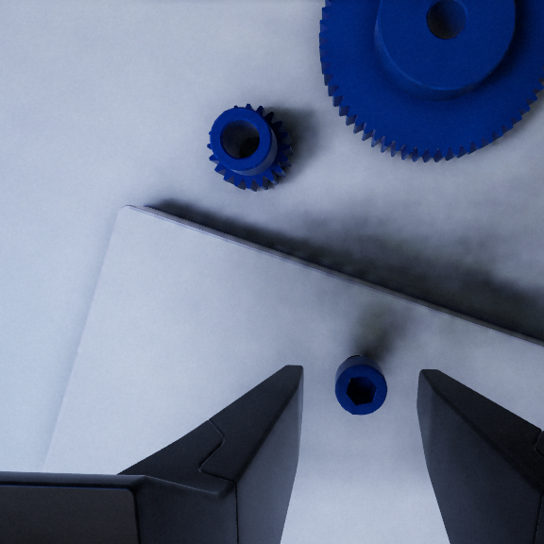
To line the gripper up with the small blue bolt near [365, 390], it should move 0.2 centimetres right and 0.4 centimetres down.
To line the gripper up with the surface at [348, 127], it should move 0.2 centimetres left and 6.1 centimetres up.
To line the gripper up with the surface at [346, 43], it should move 0.3 centimetres left and 8.1 centimetres up.
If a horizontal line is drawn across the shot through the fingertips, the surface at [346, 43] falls above it.
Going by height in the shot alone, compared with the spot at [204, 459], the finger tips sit higher.
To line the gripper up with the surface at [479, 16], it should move 2.8 centimetres right and 8.5 centimetres up.
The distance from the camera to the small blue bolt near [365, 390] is 11.4 centimetres.
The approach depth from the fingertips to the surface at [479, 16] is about 2.6 centimetres.
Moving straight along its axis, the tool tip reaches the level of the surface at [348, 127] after 4.2 centimetres.
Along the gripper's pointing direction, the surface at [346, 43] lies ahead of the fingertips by 3.5 centimetres.
